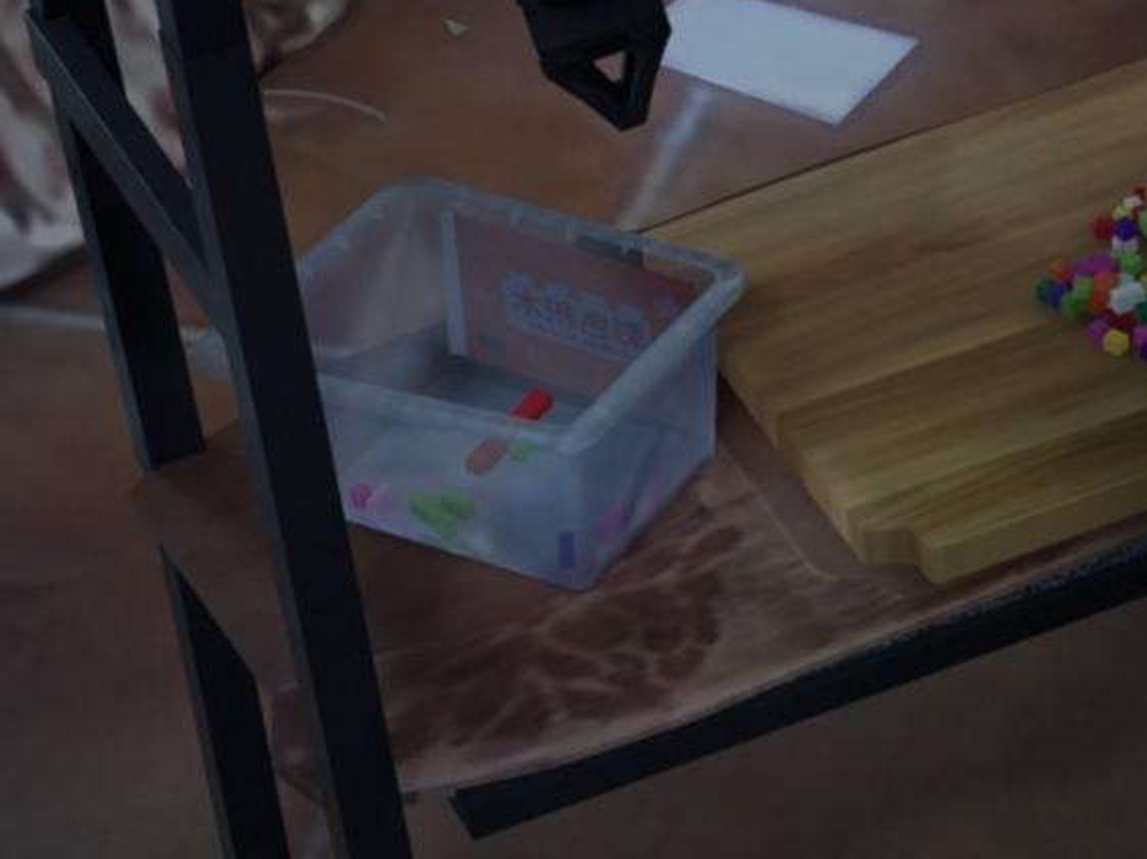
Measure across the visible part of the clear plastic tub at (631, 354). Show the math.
Physical size ≈ 18.0 cm
Edges: (451, 550), (545, 208)
Apparent size = √((545 - 451)² + (550 - 208)²) = 355 px
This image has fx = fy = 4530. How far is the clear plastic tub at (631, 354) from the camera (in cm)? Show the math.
Depth = focal length × physical size / apparent size = 4530 × 18.0 / 355 = 229.7 cm
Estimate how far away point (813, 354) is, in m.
2.325
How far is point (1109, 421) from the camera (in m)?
2.258
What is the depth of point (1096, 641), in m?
2.809
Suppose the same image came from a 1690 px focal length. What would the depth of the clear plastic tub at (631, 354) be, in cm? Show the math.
Depth = focal length × physical size / apparent size = 1690 × 18.0 / 355 = 85.7 cm
